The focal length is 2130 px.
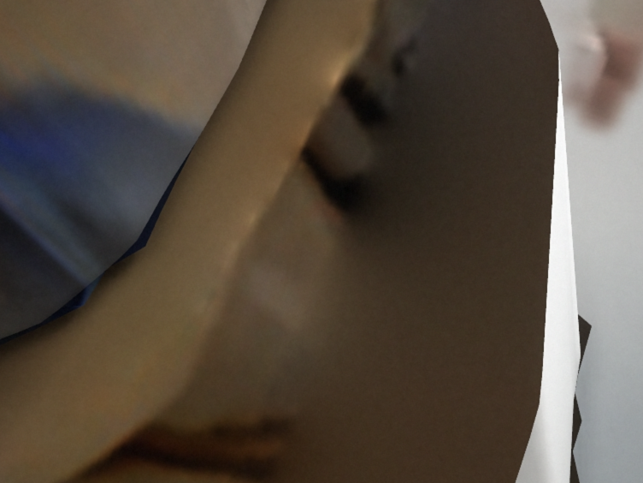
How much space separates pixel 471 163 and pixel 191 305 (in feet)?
0.237

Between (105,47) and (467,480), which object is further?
(467,480)

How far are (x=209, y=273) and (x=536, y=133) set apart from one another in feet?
0.271

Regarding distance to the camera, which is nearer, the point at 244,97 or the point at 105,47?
the point at 105,47

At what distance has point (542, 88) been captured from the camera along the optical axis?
0.497 meters

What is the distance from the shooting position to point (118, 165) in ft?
1.444

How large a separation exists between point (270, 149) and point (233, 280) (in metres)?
0.032

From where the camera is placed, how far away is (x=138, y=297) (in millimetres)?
481

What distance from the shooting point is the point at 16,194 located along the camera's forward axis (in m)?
0.397

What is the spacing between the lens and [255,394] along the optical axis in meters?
0.476

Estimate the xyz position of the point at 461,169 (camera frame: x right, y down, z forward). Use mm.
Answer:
(32, -16, 491)

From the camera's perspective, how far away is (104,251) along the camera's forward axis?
0.467 meters

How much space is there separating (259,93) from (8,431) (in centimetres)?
9.6

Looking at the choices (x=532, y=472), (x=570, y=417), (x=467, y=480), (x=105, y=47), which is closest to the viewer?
(x=105, y=47)

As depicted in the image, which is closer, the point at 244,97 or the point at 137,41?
the point at 137,41

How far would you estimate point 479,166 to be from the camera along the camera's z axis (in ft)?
1.613

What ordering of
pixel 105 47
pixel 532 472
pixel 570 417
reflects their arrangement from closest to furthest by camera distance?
1. pixel 105 47
2. pixel 532 472
3. pixel 570 417

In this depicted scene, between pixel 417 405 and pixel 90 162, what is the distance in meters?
0.101

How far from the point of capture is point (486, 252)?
1.594 feet

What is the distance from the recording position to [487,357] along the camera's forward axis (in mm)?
479

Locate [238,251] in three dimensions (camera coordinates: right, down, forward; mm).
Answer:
(-19, 2, 485)

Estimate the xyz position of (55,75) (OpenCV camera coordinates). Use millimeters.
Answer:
(-47, -29, 378)

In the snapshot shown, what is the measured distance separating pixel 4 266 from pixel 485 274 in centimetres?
11.6
